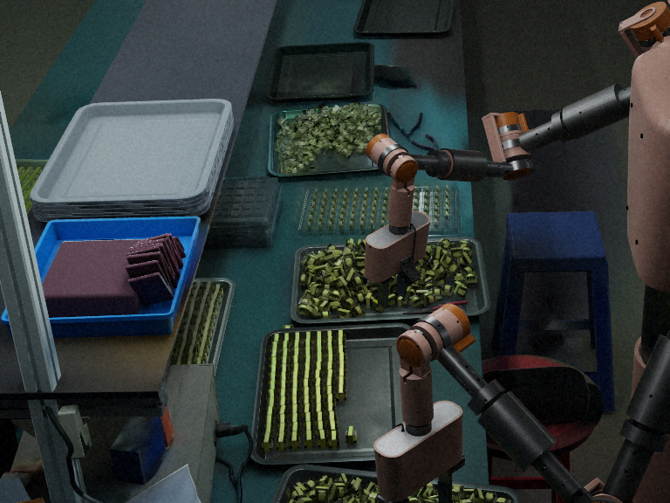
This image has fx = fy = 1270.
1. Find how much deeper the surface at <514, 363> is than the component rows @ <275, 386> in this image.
About 50 centimetres.
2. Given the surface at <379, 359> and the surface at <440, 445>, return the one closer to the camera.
The surface at <440, 445> is closer.
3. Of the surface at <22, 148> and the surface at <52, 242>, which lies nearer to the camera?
The surface at <52, 242>, it seems.
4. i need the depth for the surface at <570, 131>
It's 240 centimetres away.
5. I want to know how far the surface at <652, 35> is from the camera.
Estimated at 223 centimetres.
